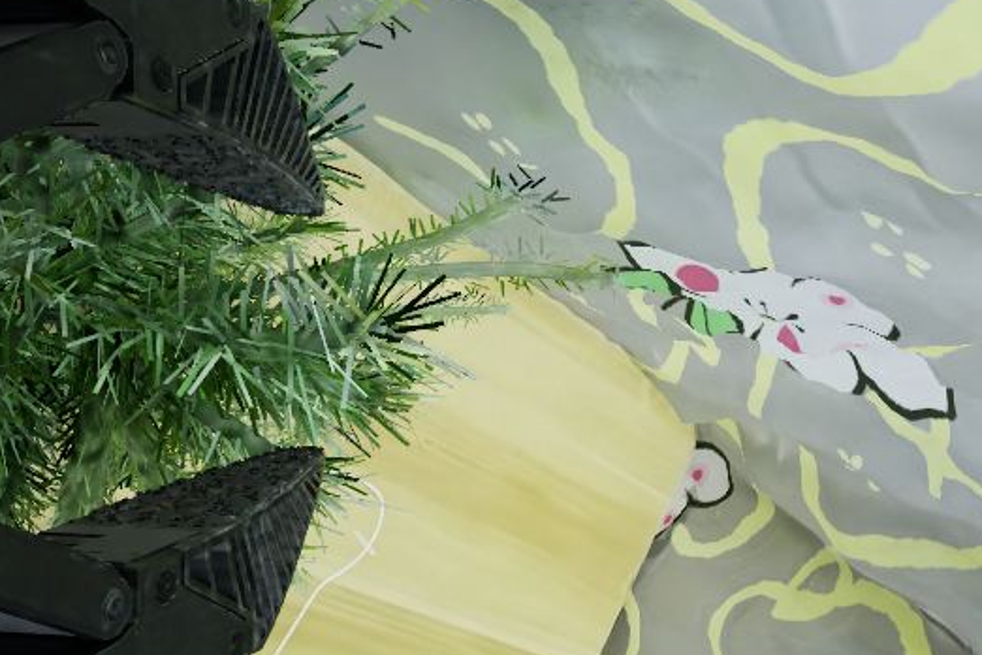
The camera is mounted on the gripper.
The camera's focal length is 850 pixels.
(1) How far apart sideways are the gripper tips and the surface at [275, 221], and in what direction in cm? A rough figure will do. Write numbers in words.
Solution: seven centimetres left
(2) What's the distance from the claw tips to the surface at [104, 422] in cm? A rough figure will do. Write numbers in words.
Solution: eight centimetres
(3) How far the fingers are from the surface at [279, 226] in cm? A rough figure will do. Write numbers in words.
Solution: sixteen centimetres
(4) How far does the hand need to go straight ahead to be even with the surface at [275, 221] in cm? A rough figure will do. Write numbers in words.
Solution: thirteen centimetres
(5) In the picture from the camera on the wrist, what's the up/down difference between the surface at [275, 221] and the gripper's direction line in cm? A rough figure will do. Write numbers in words.
Solution: four centimetres up
